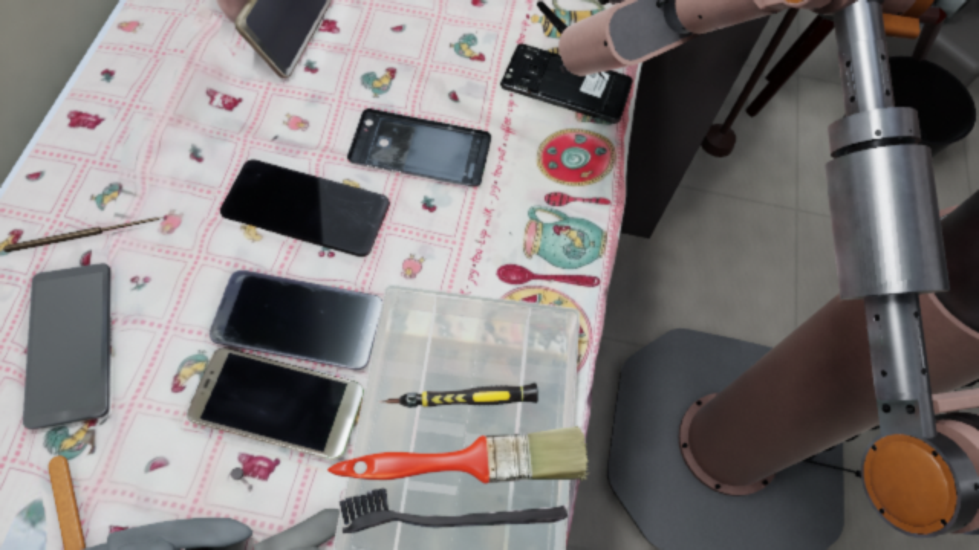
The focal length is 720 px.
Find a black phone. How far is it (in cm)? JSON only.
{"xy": [338, 220], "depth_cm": 74.9}
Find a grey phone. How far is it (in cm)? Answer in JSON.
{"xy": [54, 344], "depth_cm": 66.9}
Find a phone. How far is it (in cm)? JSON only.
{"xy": [344, 326], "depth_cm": 69.8}
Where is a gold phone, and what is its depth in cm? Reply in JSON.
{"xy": [236, 382], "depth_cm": 66.5}
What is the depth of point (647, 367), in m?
1.548
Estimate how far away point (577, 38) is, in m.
0.596
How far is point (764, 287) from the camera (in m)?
1.685
